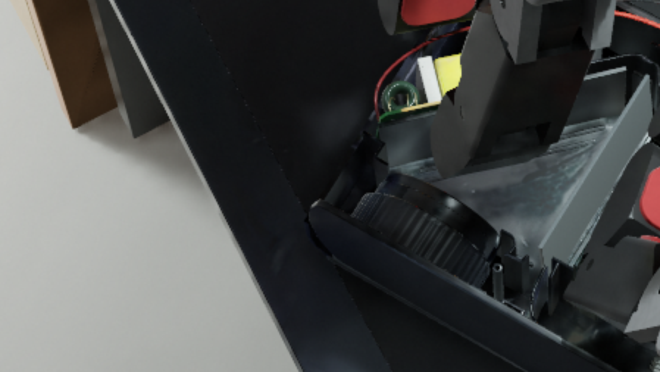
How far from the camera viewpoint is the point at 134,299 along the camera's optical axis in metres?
2.732

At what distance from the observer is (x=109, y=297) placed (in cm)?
273.3

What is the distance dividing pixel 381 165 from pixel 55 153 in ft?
2.874

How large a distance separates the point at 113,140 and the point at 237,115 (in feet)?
2.601

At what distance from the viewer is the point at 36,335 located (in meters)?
2.727

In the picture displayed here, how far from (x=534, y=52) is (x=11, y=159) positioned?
1072 mm

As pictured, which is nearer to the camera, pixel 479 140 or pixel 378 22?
pixel 479 140

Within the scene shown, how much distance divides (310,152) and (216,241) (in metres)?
0.774

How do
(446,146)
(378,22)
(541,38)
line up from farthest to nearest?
(378,22), (446,146), (541,38)

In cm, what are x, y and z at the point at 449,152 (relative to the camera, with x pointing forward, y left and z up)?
(185.8, -5.2, 1.5)

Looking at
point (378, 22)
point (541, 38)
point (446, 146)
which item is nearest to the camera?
point (541, 38)

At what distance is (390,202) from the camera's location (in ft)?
6.196

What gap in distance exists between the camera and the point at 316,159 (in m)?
1.970

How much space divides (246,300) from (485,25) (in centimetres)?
97.8

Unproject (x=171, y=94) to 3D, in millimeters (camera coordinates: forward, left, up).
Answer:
(1986, 74, 42)

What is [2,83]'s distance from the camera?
9.137 ft

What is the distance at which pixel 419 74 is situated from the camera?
6.283ft

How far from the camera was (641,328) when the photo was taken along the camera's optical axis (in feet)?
5.745

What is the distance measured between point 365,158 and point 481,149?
0.139 m

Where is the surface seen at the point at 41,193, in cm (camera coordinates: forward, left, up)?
(275.8, 18.6, -0.5)

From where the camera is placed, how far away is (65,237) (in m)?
2.748

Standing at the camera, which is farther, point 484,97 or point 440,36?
point 440,36
